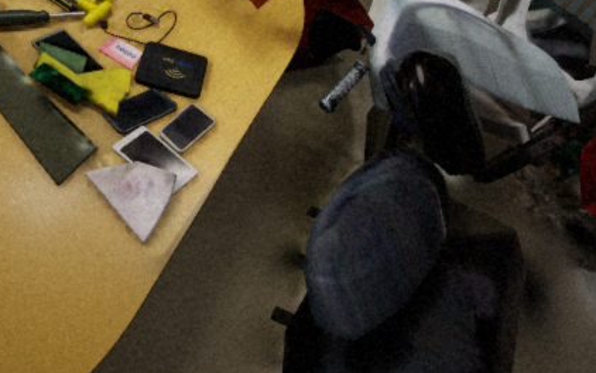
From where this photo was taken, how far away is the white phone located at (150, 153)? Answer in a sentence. The white phone located at (150, 153) sits 83.4 centimetres from the camera.
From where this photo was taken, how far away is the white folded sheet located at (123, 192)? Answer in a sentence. The white folded sheet located at (123, 192) sits 78.0 centimetres from the camera.
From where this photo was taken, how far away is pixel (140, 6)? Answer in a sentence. Pixel (140, 6) sits 98.4 centimetres from the camera.
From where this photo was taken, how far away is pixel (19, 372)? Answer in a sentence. Pixel (19, 372) sits 65.4 centimetres from the camera.
